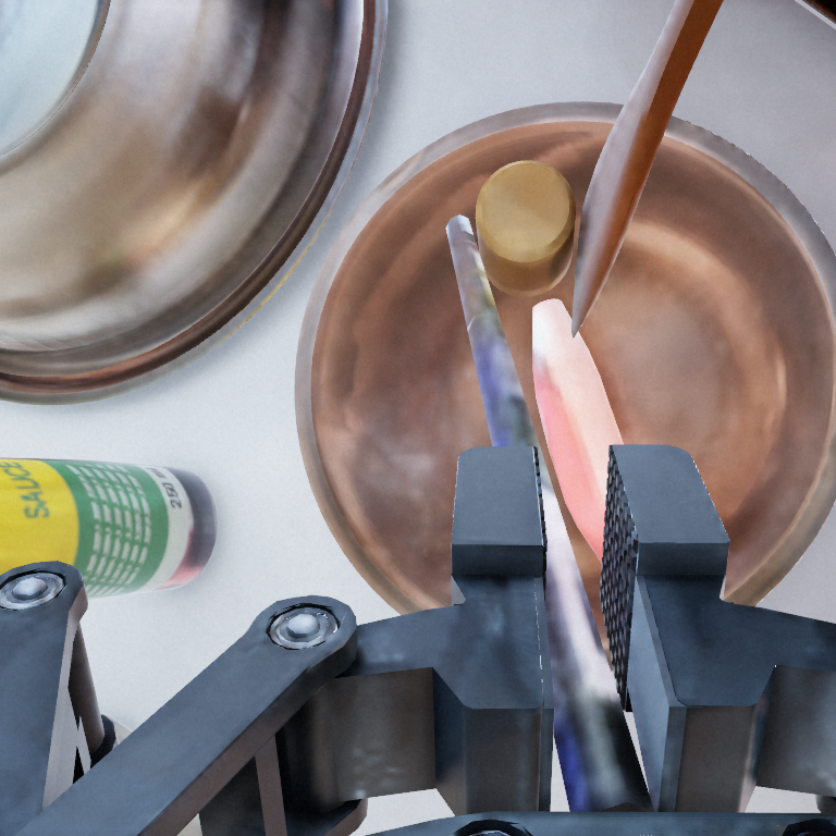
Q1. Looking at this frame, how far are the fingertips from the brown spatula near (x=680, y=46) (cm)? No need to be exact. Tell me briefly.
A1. roughly 14 cm

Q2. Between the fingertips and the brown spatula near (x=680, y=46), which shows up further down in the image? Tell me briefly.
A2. The fingertips are further down in the image.

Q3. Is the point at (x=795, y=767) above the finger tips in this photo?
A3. no

